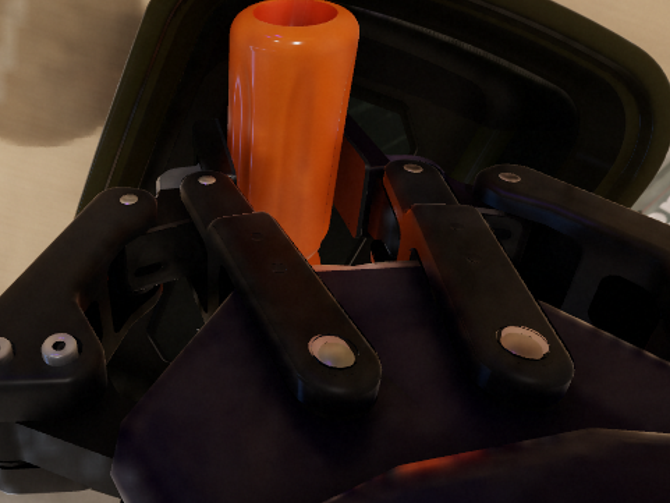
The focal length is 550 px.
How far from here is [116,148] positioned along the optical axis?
140mm

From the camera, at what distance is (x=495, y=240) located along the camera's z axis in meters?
0.106

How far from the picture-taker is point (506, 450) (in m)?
0.051

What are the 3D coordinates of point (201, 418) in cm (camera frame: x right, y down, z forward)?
(-1.9, 2.2, 7.3)

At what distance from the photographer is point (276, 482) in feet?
0.225

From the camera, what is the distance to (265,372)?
3.22 inches

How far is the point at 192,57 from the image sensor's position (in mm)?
170

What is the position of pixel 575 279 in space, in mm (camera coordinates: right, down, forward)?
(41, 4, 129)

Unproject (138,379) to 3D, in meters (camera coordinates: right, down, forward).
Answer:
(-0.093, 0.059, 0.246)

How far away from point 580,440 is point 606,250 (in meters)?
0.079

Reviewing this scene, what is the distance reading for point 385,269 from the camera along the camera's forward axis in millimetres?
106

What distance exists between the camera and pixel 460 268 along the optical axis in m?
0.098

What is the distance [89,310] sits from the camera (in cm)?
9.8

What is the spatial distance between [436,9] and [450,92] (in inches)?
2.19
